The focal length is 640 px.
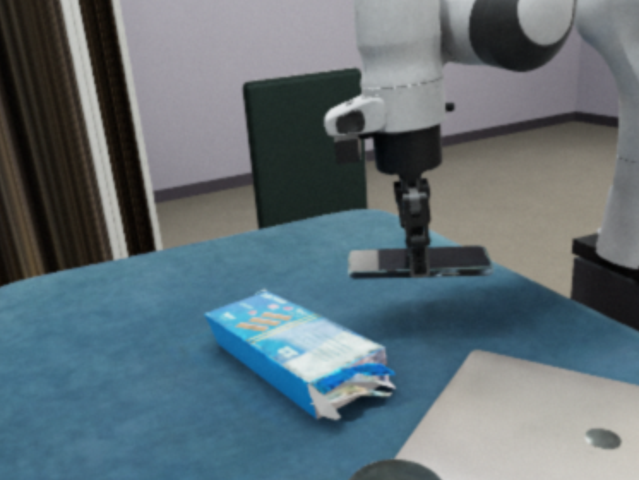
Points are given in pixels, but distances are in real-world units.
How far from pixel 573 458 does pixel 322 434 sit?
0.221 meters

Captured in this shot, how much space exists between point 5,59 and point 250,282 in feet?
2.628

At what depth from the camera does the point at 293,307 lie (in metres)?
0.765

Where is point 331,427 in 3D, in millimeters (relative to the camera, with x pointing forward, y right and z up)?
(616, 12, -182)

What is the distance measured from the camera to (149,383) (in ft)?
2.345

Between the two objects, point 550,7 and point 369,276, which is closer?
point 550,7

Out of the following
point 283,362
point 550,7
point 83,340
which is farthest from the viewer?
point 83,340

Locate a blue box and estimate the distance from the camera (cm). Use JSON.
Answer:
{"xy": [307, 366], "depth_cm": 64.1}

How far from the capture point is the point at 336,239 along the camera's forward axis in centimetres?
110.8

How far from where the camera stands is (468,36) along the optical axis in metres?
0.636

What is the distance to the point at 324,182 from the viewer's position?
1880mm

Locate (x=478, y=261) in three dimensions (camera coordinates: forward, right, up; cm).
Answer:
(74.8, 18.5, -2.5)

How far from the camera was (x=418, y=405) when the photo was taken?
641mm

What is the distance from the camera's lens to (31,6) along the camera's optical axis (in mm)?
1392

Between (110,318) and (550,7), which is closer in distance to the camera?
(550,7)

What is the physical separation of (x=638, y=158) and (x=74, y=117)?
4.005 ft

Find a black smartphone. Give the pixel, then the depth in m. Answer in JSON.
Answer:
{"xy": [458, 264], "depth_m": 0.742}

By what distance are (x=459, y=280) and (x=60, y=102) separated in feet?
3.442

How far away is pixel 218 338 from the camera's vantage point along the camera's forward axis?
0.773 metres
